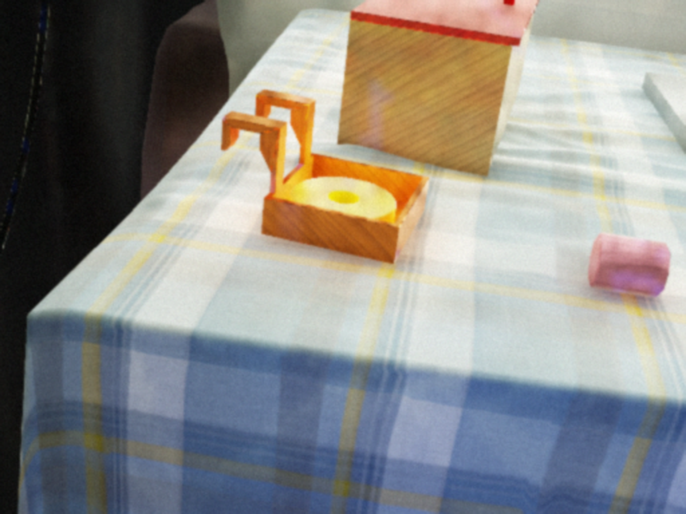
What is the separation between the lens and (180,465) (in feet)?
0.993

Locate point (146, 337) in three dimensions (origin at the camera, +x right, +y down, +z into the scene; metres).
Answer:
(-0.064, 0.026, 0.281)

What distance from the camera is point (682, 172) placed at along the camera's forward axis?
461 millimetres

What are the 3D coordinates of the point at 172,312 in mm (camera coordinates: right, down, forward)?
(-57, 19, 288)

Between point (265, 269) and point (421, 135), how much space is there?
142 millimetres

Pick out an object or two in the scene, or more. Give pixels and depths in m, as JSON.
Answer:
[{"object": "basket", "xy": [316, 228], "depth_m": 0.336}]

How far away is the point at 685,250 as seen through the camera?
371mm

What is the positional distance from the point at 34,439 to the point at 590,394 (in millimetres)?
191

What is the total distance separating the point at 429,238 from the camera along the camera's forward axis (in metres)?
0.358

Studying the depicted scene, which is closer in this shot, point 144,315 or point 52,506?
point 144,315

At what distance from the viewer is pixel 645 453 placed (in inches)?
11.04

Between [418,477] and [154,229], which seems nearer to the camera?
[418,477]

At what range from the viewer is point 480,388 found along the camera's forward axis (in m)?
0.276

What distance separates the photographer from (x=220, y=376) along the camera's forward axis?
0.284 meters

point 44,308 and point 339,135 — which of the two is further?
point 339,135

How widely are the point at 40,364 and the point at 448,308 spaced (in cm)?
14.2

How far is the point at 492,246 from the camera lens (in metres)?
0.357

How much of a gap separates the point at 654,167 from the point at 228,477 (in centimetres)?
29.2
